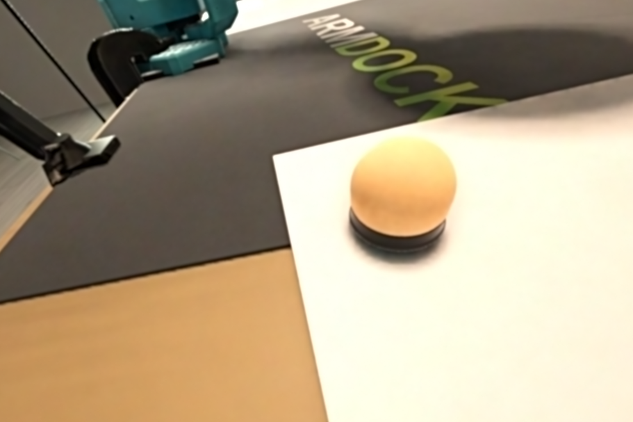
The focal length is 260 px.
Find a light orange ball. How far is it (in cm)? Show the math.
Pixel: (400, 198)
Opposite edges: (383, 248), (419, 136)
Span in the image = sqrt((419 - 383)^2 + (248 - 136)^2) = 118 px
Real span: about 2.9 cm
Depth = focal length * real span / span in the image = 260 * 2.9 / 118 = 6.4 cm
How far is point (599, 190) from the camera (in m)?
0.072
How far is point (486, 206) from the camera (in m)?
0.076
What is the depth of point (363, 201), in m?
0.066
